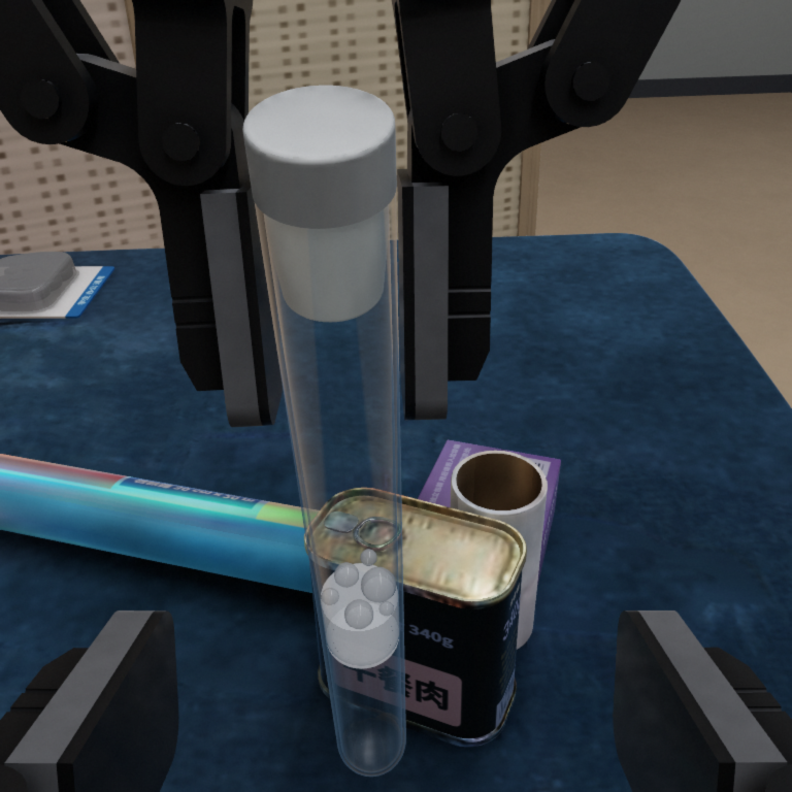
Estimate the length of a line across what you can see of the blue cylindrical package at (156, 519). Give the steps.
Physical size ≈ 4.4 cm
Edge pixels: (148, 559), (164, 482)
Size in the image = sqrt((164 - 148)^2 + (559 - 482)^2) = 79 px
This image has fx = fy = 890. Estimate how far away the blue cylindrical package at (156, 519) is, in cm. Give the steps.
Depth = focal length * physical size / size in the image = 890 * 4.4 / 79 = 49.6 cm
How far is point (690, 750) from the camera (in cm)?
9.3
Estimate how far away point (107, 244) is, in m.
1.164
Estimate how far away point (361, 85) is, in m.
1.172
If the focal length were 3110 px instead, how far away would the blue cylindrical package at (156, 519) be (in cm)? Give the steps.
Depth = focal length * physical size / size in the image = 3110 * 4.4 / 79 = 173.2 cm
